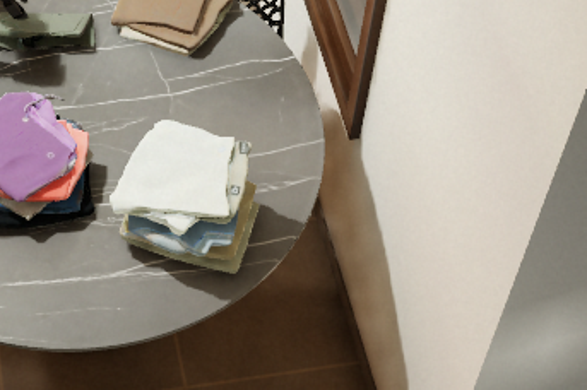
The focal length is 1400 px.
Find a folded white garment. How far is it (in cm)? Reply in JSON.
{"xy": [156, 187], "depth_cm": 322.9}
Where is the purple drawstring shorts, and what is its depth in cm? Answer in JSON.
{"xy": [23, 125], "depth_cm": 337.2}
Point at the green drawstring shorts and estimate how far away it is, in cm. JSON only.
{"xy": [47, 26], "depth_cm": 367.9}
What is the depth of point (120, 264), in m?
3.27
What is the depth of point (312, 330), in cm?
403.7
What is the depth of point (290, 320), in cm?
405.8
